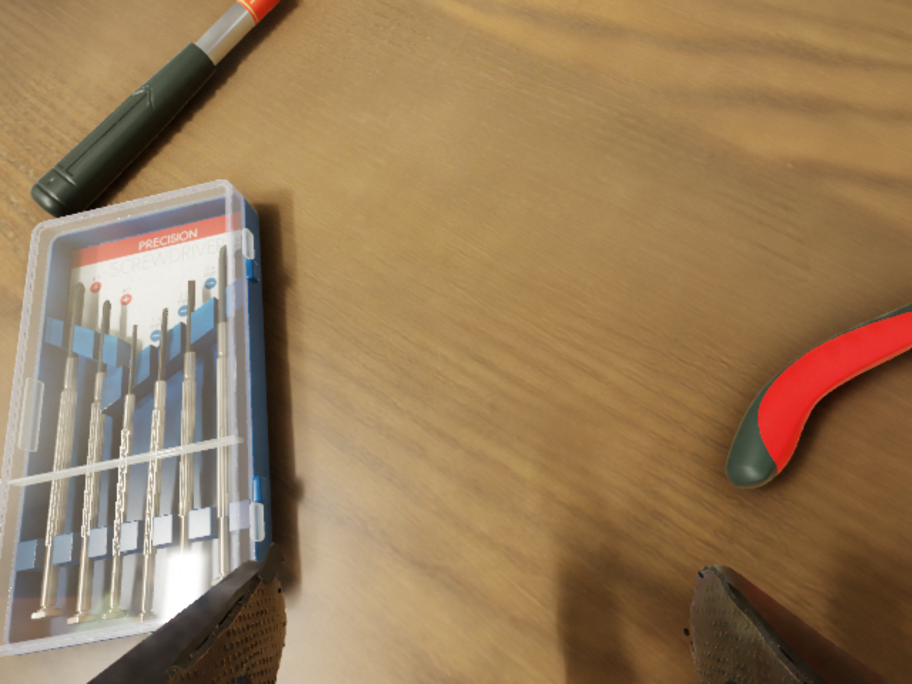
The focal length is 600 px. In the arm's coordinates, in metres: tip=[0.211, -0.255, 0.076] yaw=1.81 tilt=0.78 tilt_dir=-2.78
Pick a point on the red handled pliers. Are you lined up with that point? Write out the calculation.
Red handled pliers: pixel (818, 376)
Spot straight below the gripper: (514, 585)
Offset right in the image ≈ 0.075 m
Offset up in the image ≈ 0.047 m
Image right, in the arm's axes = (cos(yaw), sin(yaw)) = (cos(1.81), sin(1.81)) = (-0.237, 0.972)
Image up, in the arm's axes = (-sin(yaw), cos(yaw)) = (-0.972, -0.237)
Move = offset right × image right + offset up × image up = 0.075 × (-0.237, 0.972) + 0.047 × (-0.972, -0.237) = (-0.063, 0.062) m
Goal = tip + move = (0.211, -0.255) + (-0.063, 0.062) = (0.148, -0.193) m
Length of the move = √((-0.063)² + 0.062²) = 0.088 m
Lined up (within 0.02 m)? 0.088 ≥ 0.02, so no
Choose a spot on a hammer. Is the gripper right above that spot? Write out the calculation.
Hammer: pixel (103, 150)
Spot straight below the gripper: (514, 585)
Offset right in the image ≈ -0.140 m
Offset up in the image ≈ 0.142 m
Image right, in the arm's axes = (cos(yaw), sin(yaw)) = (cos(1.81), sin(1.81)) = (-0.237, 0.972)
Image up, in the arm's axes = (-sin(yaw), cos(yaw)) = (-0.972, -0.237)
Move = offset right × image right + offset up × image up = -0.140 × (-0.237, 0.972) + 0.142 × (-0.972, -0.237) = (-0.105, -0.170) m
Goal = tip + move = (0.211, -0.255) + (-0.105, -0.170) = (0.106, -0.425) m
Length of the move = √((-0.105)² + (-0.170)²) = 0.200 m
Lined up (within 0.02 m)? 0.200 ≥ 0.02, so no
